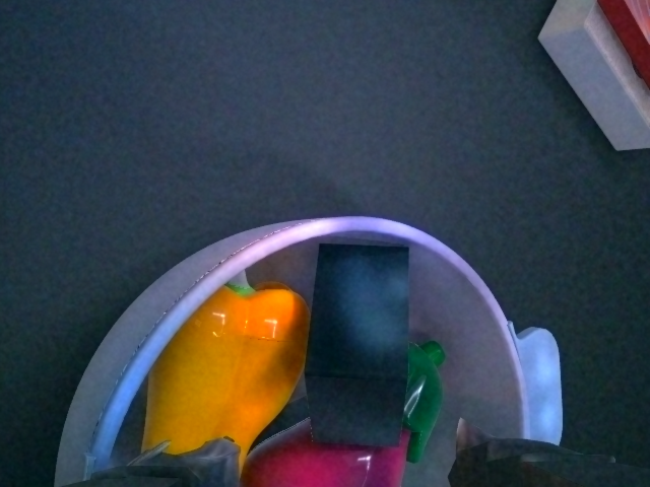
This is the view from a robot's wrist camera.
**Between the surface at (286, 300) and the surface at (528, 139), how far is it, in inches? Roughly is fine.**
6 in

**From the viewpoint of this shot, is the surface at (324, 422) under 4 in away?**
No

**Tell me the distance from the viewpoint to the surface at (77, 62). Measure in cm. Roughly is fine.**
16 cm

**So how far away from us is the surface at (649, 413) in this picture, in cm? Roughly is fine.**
32 cm

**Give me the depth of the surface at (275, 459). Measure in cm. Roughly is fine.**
16 cm

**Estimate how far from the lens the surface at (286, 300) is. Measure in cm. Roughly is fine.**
15 cm

